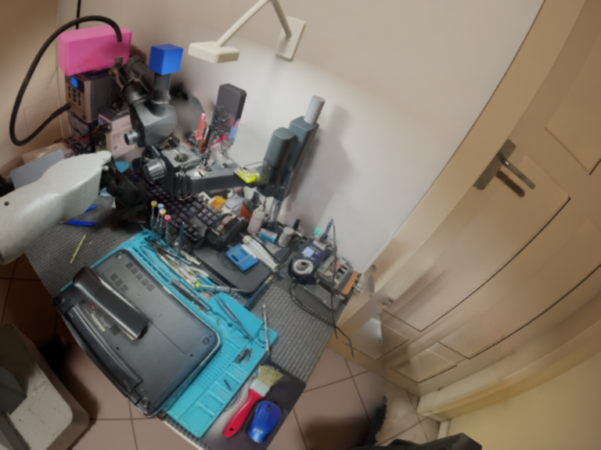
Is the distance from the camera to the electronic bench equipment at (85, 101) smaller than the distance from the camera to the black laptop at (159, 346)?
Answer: No.
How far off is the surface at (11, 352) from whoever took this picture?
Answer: Its depth is about 571 mm.
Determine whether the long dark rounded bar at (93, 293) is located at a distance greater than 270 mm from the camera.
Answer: Yes.
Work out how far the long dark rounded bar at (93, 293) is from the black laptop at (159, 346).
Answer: The distance is about 182 mm.
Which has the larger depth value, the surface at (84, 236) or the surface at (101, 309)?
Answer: The surface at (84, 236) is farther.
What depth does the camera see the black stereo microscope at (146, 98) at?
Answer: About 553 mm from the camera.
